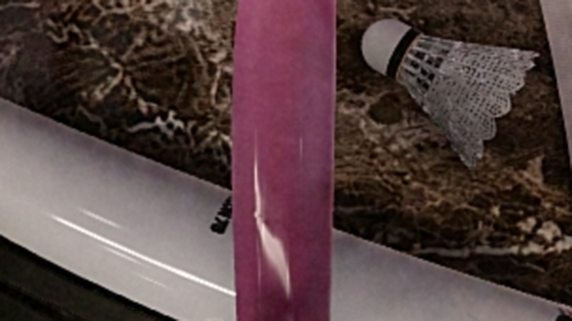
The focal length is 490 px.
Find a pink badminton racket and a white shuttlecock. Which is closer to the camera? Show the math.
Pink badminton racket: pixel (274, 310), depth ≈ 11.7 cm
White shuttlecock: pixel (403, 46), depth ≈ 21.7 cm
Depths: 11.7 < 21.7
Answer: pink badminton racket
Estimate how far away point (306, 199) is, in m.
0.115
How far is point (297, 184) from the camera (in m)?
0.113
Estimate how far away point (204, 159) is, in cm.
24.6
